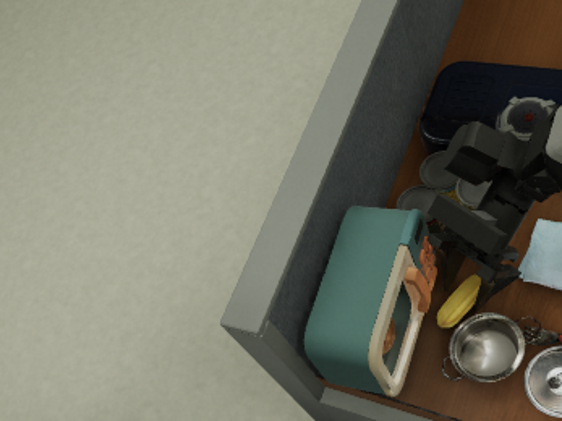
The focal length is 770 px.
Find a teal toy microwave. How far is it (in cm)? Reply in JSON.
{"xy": [395, 242], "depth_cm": 94.5}
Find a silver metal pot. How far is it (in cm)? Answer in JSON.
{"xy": [480, 355], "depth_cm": 101.6}
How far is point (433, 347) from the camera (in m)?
1.040
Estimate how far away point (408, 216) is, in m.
0.957
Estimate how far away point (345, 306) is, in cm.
92.4
